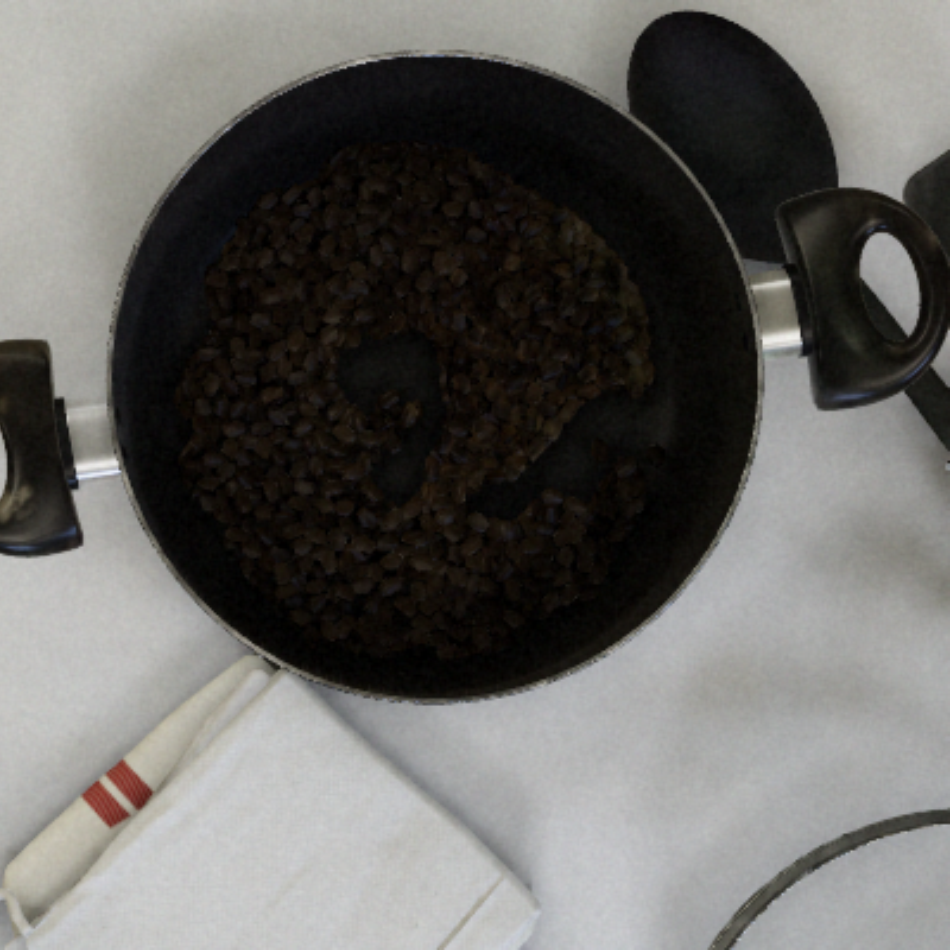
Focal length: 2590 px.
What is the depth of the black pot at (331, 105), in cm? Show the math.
Physical size ≈ 25.4 cm
Opposite edges: (223, 128), (653, 619)
Apparent size = sqrt((653 - 223)^2 + (619 - 128)^2) = 653 px
Depth = focal length * physical size / apparent size = 2590 * 25.4 / 653 = 100.7 cm
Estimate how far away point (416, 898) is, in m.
1.02
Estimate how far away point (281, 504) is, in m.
1.05
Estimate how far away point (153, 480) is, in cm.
104.5
